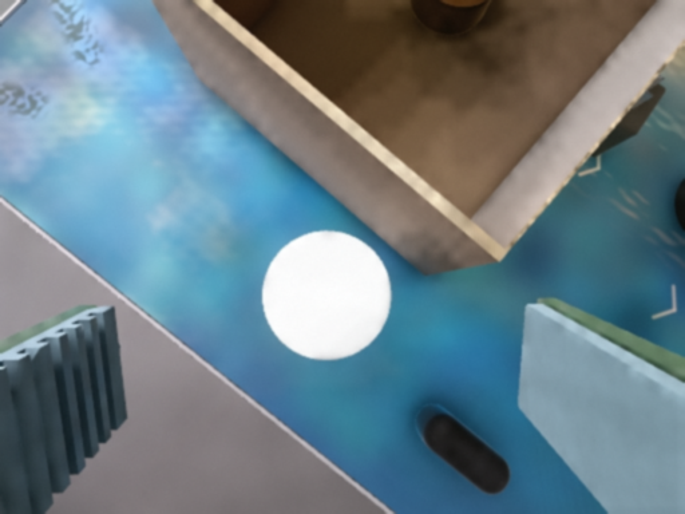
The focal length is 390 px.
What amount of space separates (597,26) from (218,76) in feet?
0.880

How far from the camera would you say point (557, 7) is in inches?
11.17

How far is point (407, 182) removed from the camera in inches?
6.05

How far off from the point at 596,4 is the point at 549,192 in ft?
0.733

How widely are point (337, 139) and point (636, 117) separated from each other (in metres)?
0.192

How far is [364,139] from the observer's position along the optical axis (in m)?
0.155

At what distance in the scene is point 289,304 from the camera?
0.152 metres

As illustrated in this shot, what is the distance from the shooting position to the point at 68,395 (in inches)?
2.48

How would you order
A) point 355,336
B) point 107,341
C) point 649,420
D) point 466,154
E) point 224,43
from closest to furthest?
1. point 649,420
2. point 107,341
3. point 355,336
4. point 224,43
5. point 466,154

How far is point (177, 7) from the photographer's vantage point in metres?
0.180

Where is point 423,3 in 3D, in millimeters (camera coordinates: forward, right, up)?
(260, 53, 168)

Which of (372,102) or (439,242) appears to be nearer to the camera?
(439,242)

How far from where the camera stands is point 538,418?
7.4cm

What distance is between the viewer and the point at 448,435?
0.211m

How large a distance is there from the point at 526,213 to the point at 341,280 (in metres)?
0.082

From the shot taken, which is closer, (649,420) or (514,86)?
(649,420)

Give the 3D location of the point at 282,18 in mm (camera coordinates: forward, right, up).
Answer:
(275, -42, 167)
